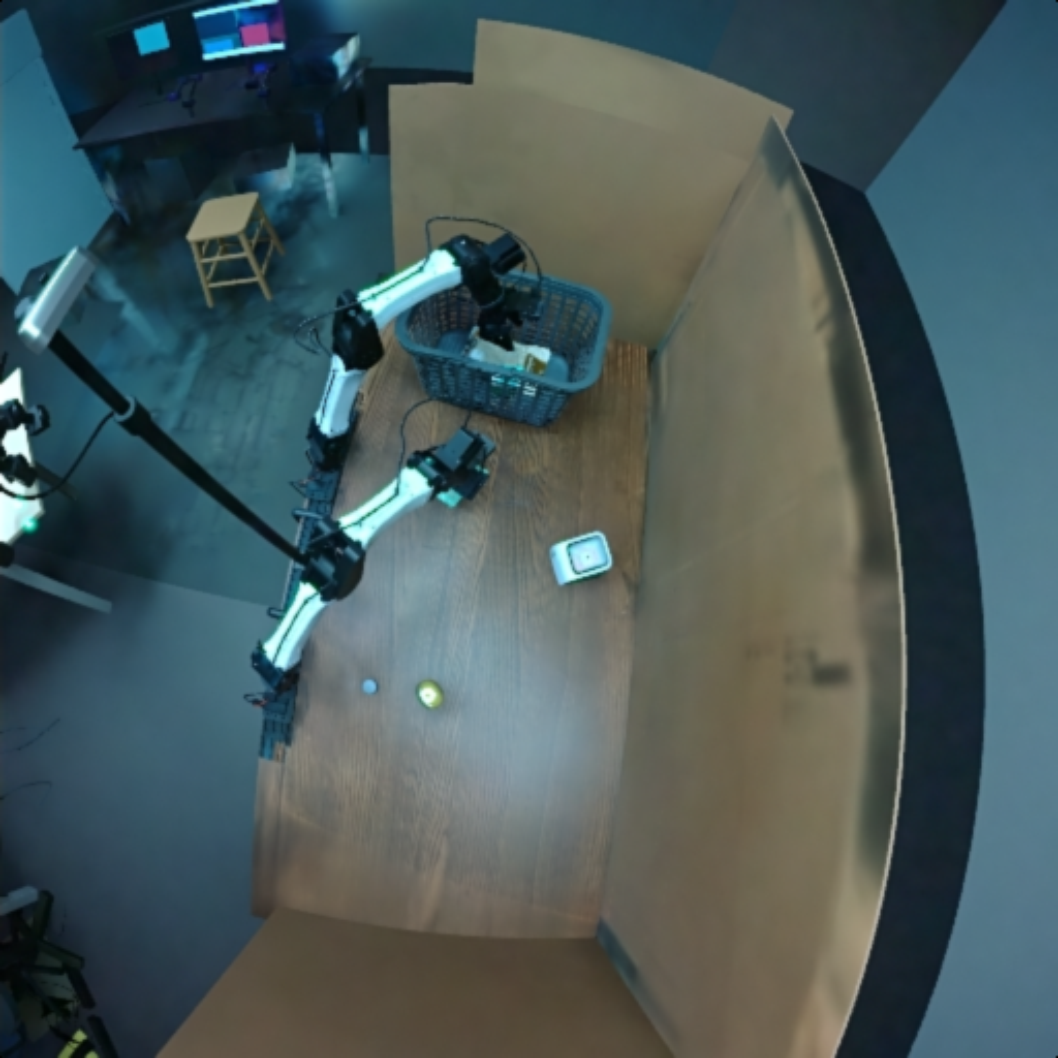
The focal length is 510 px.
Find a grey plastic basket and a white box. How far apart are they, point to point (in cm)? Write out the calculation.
Grey plastic basket: pixel (455, 339), depth ≈ 128.7 cm
White box: pixel (573, 565), depth ≈ 111.7 cm
Gap in the image plane ≈ 64.7 cm
Depth gap = 128.7 - 111.7 = 17.0 cm
Straight-line distance = sqrt(gap in the image plane^2 + depth gap^2) = sqrt(64.7^2 + 17.0^2) = 66.9 cm
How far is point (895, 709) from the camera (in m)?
0.359
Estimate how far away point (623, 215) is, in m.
0.979
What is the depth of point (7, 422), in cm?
87.5
